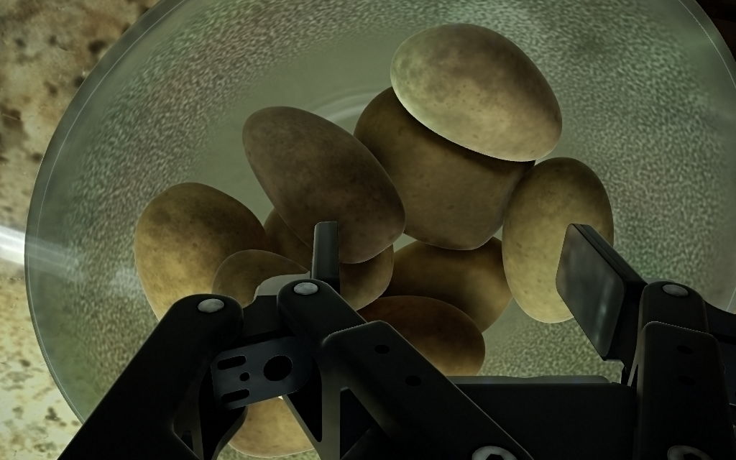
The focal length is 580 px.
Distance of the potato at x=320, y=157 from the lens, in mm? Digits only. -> 232
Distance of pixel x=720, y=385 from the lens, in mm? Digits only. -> 87
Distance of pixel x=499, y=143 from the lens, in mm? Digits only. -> 239
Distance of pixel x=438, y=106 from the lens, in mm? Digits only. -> 227
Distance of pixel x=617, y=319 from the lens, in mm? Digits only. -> 134
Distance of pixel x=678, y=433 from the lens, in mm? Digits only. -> 77
